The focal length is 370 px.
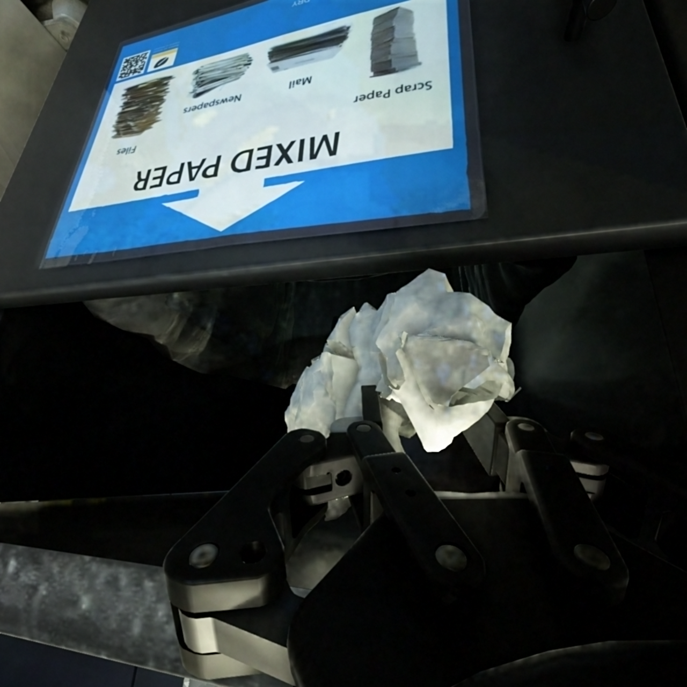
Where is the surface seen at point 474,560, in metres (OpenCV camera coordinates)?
(0.024, 0.039, 0.067)

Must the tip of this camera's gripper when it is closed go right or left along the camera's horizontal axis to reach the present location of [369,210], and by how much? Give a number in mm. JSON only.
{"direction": "left", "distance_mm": 21}

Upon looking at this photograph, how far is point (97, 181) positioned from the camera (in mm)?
269

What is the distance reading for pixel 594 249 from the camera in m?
0.17

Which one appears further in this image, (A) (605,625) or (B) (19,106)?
(B) (19,106)

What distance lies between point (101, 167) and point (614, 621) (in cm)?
35.7

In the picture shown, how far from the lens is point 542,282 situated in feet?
0.89

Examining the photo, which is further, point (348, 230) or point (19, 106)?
point (19, 106)

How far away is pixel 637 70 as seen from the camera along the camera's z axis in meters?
0.18

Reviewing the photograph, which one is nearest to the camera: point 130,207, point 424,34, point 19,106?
point 424,34

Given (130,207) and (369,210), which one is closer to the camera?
(369,210)

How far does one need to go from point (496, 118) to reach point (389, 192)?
0.229ft

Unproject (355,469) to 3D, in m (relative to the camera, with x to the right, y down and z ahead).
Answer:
(0.004, 0.041, 0.119)

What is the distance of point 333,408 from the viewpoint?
17.6cm

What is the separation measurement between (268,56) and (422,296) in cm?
23.2

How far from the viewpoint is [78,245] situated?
0.25 metres

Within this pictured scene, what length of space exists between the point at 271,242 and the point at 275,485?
149 millimetres

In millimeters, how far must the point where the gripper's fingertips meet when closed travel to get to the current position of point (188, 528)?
179

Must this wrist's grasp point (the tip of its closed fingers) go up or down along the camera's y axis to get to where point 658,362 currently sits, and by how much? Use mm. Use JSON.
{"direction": "up", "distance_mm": 20}

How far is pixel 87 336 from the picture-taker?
0.35 m

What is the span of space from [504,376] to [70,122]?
39.3cm

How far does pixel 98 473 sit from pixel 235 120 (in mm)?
338

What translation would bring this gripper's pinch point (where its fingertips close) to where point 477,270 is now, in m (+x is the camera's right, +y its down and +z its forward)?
(0.107, -0.105, 0.218)

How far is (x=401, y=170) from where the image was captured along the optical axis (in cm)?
19.7

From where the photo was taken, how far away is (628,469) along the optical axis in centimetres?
10.2

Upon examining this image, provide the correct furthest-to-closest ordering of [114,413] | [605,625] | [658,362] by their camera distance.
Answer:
[114,413], [658,362], [605,625]

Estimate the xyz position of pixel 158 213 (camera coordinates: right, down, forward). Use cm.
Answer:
(-12.0, -8.4, 23.9)
